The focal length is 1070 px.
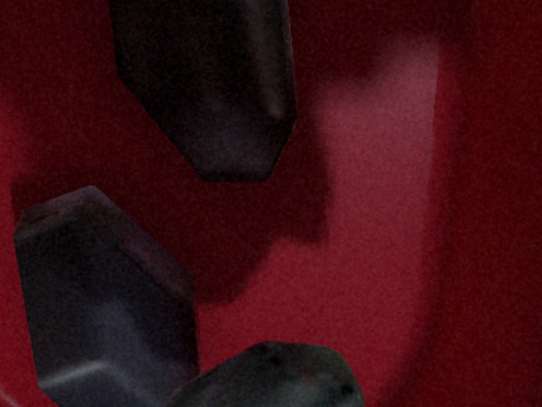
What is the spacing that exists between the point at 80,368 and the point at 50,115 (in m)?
0.054

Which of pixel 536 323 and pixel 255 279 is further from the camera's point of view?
pixel 255 279

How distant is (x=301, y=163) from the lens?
0.219 metres

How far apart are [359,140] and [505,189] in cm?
3.6

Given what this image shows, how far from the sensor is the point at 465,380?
0.722 ft

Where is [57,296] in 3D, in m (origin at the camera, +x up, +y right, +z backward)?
(-0.019, -0.043, -0.217)

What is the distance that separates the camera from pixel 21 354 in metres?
0.245

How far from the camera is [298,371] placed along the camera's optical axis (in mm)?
169

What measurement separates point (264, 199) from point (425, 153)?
3.5 centimetres

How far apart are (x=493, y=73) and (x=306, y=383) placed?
67 mm

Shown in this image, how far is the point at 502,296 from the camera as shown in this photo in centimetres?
19.7

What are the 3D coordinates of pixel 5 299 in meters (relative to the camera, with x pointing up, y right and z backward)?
(-0.021, -0.059, -0.237)

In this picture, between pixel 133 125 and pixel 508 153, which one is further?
pixel 133 125

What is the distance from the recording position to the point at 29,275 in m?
0.214

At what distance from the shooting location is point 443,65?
0.683 ft

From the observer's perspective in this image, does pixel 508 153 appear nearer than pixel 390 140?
Yes

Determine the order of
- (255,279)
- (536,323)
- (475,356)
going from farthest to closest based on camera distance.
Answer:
(255,279)
(475,356)
(536,323)

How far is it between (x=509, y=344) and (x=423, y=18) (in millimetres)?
63

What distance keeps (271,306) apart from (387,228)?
32 mm

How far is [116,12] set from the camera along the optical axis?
0.186 metres

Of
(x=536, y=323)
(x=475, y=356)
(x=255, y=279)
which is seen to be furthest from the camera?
(x=255, y=279)

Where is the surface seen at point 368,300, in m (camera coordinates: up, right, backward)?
(-0.021, 0.021, -0.237)

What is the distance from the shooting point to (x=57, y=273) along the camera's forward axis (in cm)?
21.4
